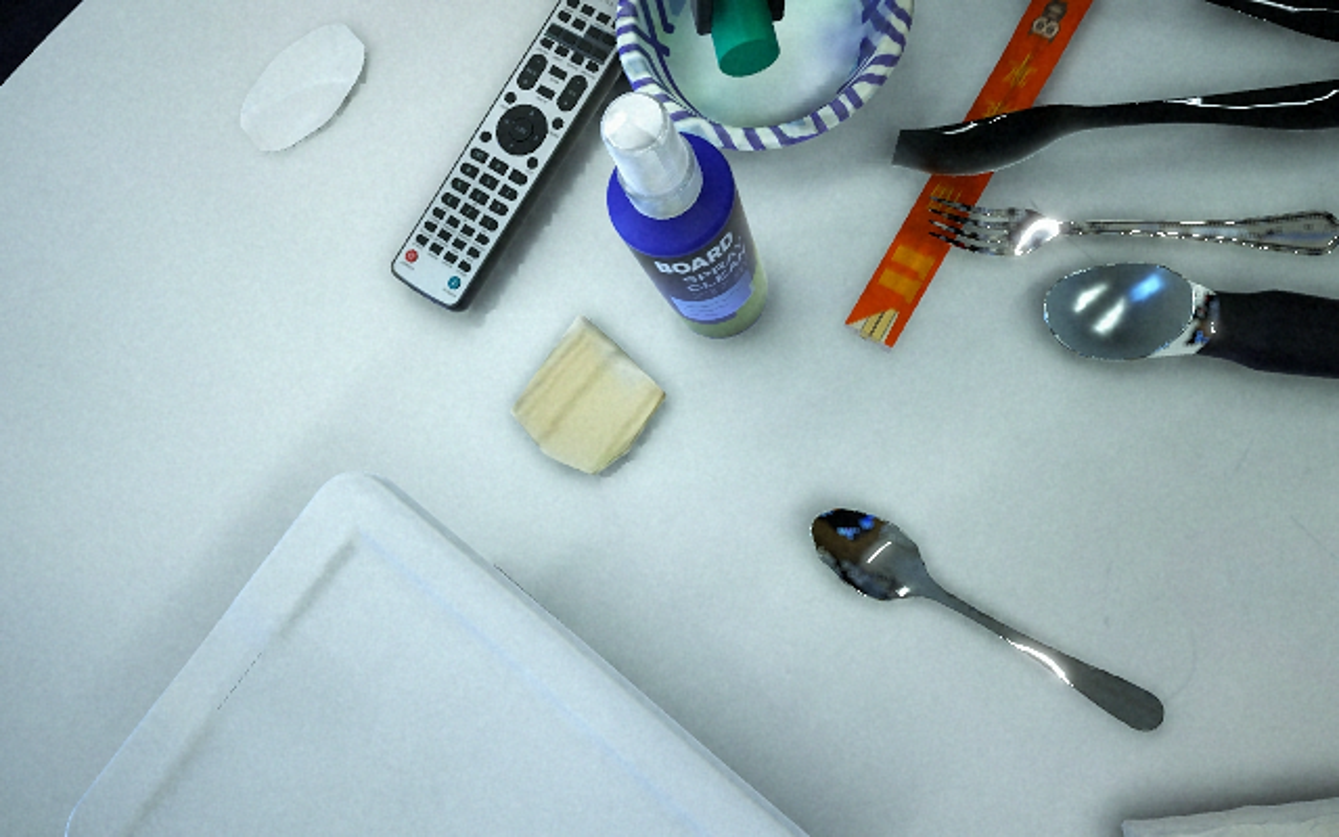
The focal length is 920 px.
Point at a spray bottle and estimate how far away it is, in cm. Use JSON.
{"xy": [701, 293], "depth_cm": 40.1}
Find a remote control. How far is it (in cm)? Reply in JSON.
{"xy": [522, 151], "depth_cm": 49.8}
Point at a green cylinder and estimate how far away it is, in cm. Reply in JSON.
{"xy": [750, 28], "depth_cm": 41.9}
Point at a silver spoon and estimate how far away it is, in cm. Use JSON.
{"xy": [883, 576], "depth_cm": 44.6}
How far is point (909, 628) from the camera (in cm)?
44.2
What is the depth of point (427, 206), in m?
0.529
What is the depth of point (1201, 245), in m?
0.442
